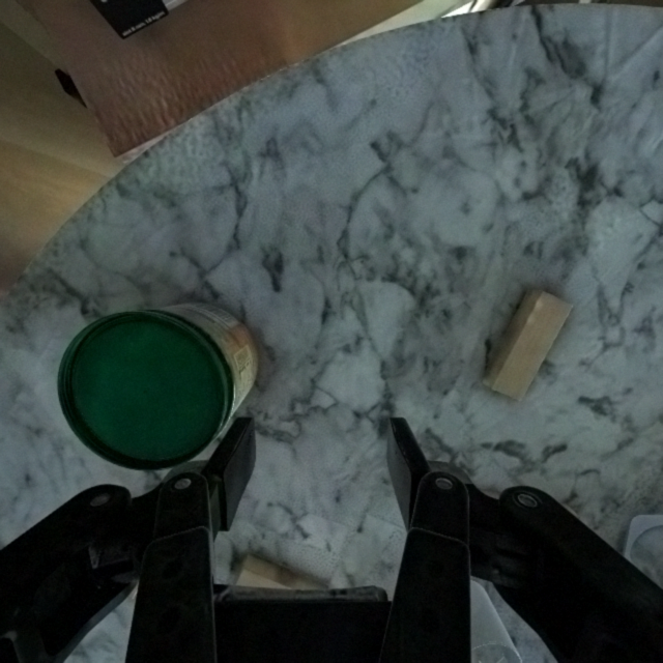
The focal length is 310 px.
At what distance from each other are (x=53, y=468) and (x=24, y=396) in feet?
0.20

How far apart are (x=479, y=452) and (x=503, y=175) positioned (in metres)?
0.20

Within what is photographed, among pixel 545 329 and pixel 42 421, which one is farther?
pixel 42 421

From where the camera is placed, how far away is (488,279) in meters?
0.22

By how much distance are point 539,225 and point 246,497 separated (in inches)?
11.76

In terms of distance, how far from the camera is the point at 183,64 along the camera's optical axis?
22.3cm

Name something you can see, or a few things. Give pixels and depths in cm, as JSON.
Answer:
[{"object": "wooden block", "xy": [530, 332], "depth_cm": 21.4}, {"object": "green lid", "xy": [166, 406], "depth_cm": 16.6}]

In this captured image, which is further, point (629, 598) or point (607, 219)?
point (607, 219)

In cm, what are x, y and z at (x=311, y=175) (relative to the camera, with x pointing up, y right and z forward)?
(10.5, -1.4, 21.0)

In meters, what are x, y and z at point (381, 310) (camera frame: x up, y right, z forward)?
(0.015, 0.036, 0.226)

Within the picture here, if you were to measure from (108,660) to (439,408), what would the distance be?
0.36 metres

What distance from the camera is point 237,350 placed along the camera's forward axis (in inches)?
7.39

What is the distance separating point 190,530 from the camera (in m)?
0.06

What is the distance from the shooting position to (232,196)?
0.696ft

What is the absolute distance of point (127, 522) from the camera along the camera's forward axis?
0.08 metres

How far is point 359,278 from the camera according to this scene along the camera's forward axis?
0.22 m

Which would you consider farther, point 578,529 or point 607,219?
point 607,219

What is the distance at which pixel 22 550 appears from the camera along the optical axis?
0.06m
